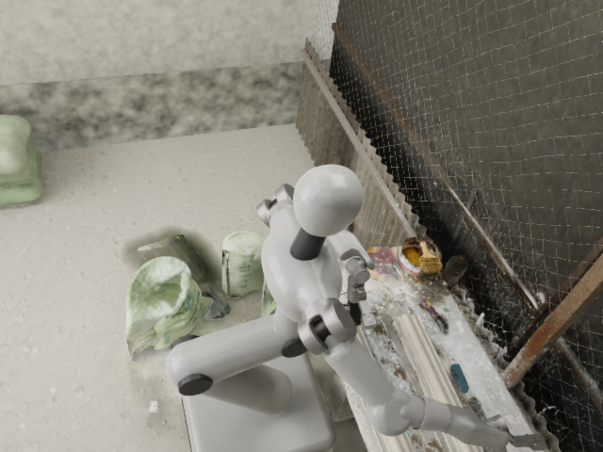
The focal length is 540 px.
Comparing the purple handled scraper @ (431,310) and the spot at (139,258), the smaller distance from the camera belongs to the purple handled scraper @ (431,310).
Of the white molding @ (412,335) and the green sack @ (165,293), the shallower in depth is the white molding.
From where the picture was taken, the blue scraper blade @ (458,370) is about 1.92 m away.
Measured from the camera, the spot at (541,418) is 1.87 m away.
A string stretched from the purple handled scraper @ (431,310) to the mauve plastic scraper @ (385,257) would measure 0.30 m.
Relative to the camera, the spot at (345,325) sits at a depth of 1.34 m.
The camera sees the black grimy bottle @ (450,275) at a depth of 2.13 m.
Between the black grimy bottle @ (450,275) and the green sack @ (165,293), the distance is 1.29 m.
